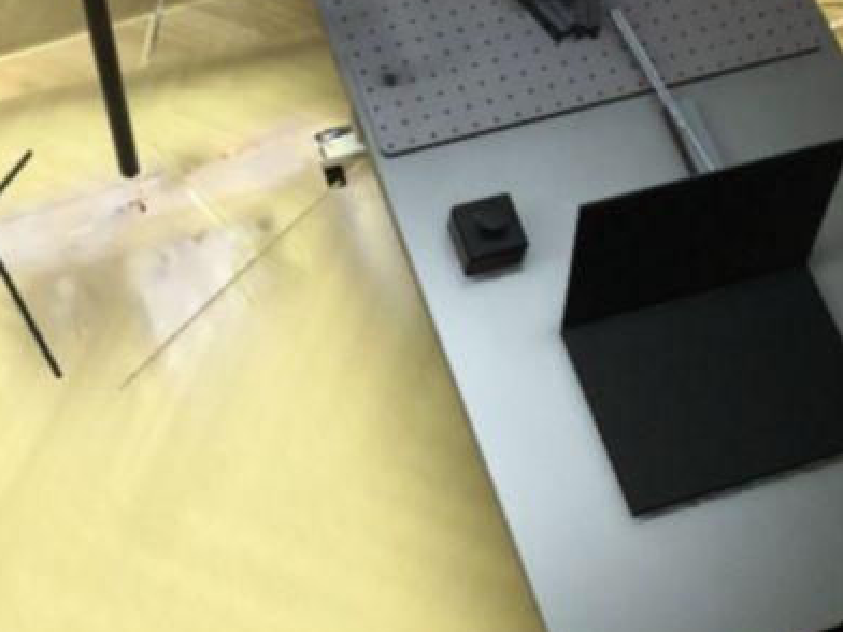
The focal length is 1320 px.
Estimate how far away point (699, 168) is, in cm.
173.5
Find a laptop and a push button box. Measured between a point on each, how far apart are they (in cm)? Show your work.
Laptop: pixel (725, 254), depth ≈ 162.0 cm
Push button box: pixel (474, 233), depth ≈ 164.2 cm
Difference across the image ≈ 30.9 cm
Depth difference = 164.2 − 162.0 = 2.2 cm
Total distance = √(difference across the image² + depth difference²) = √(30.9² + 2.2²) = 31.0 cm
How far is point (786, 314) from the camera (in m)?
1.66
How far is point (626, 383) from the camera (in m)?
1.61
